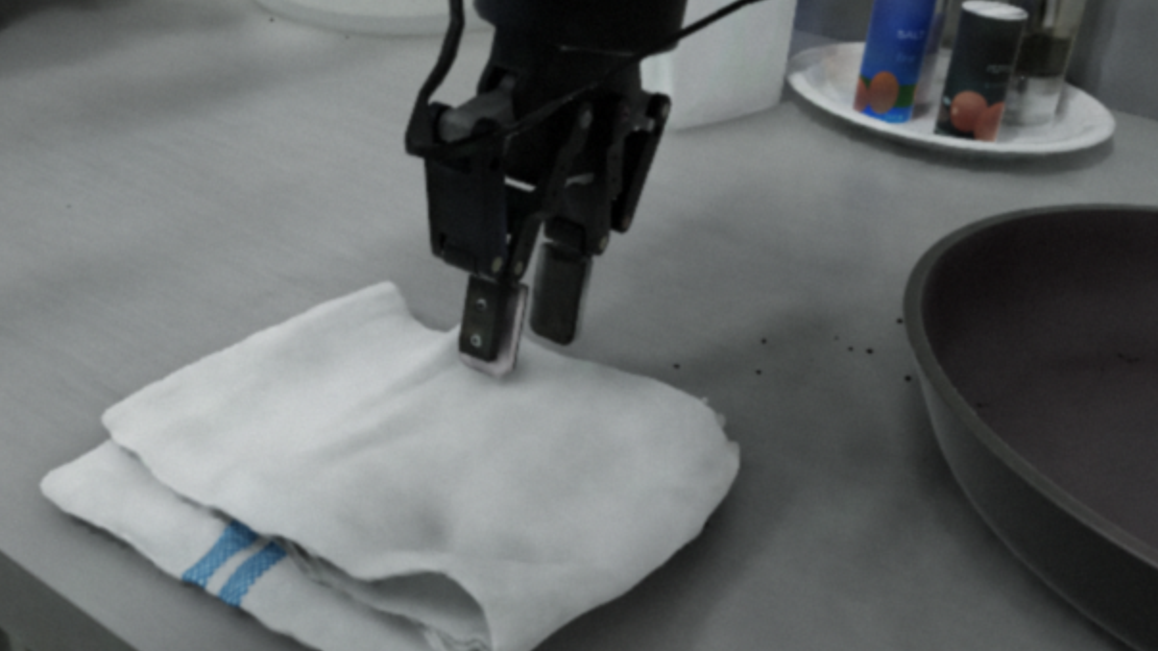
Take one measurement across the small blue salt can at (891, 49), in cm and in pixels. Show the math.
True span ≈ 4.0 cm
Opposite edges: (864, 44), (923, 56)
Apparent span = sqrt((923 - 864)^2 + (56 - 44)^2) = 60 px
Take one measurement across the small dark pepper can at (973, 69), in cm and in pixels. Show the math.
True span ≈ 4.1 cm
Opposite edges: (948, 63), (1011, 79)
Apparent span = sqrt((1011 - 948)^2 + (79 - 63)^2) = 65 px
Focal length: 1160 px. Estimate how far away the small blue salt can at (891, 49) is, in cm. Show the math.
Distance = focal length * true span / apparent span = 1160 * 4.0 / 60 = 77.3 cm
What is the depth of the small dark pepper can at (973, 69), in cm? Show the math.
Distance = focal length * true span / apparent span = 1160 * 4.1 / 65 = 73.2 cm
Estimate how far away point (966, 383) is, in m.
0.492
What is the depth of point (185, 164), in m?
0.638
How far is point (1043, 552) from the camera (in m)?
0.364
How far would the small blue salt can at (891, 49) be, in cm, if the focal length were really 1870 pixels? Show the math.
Distance = focal length * true span / apparent span = 1870 * 4.0 / 60 = 124.7 cm
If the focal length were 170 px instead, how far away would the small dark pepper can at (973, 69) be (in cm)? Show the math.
Distance = focal length * true span / apparent span = 170 * 4.1 / 65 = 10.7 cm
